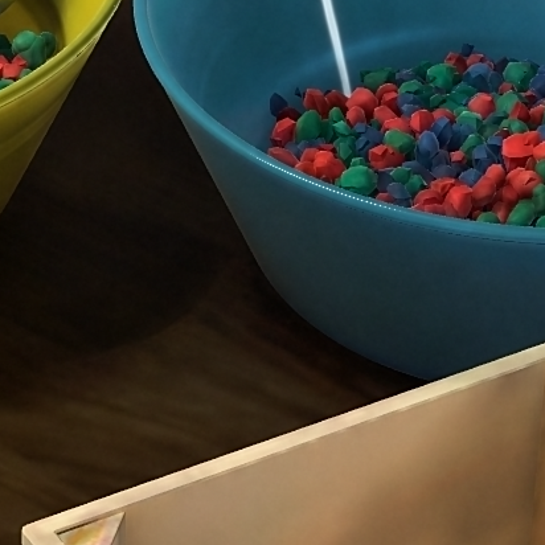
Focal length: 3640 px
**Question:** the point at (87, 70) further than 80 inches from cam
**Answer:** Nope

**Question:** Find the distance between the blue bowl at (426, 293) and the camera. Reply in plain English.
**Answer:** Somewhere near 29.5 inches.

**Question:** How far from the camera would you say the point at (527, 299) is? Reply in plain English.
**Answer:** 29.3 inches, roughly.

